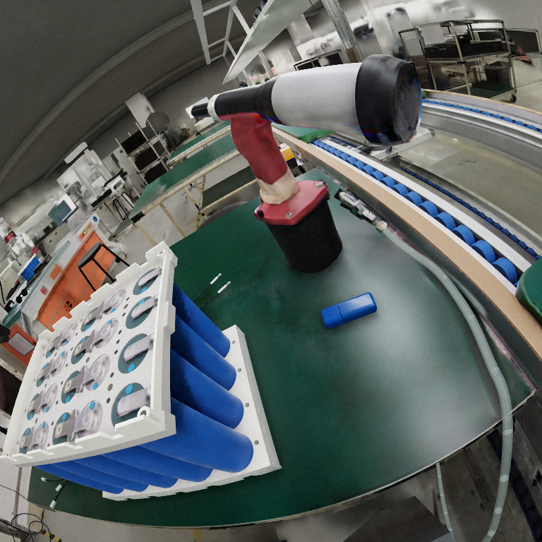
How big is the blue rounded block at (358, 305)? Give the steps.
Actual size: about 3.8 cm
Edges: (340, 313), (374, 300)
Size in pixels = sqrt((374 - 340)^2 + (313 - 300)^2) = 36 px
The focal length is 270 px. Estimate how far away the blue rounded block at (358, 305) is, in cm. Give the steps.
Depth = focal length * actual size / size in pixels = 270 * 3.8 / 36 = 28.5 cm
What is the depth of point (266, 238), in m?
0.473
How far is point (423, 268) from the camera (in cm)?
28.2
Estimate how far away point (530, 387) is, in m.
0.138
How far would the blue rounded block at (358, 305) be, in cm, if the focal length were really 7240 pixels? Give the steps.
Depth = focal length * actual size / size in pixels = 7240 * 3.8 / 36 = 764.2 cm
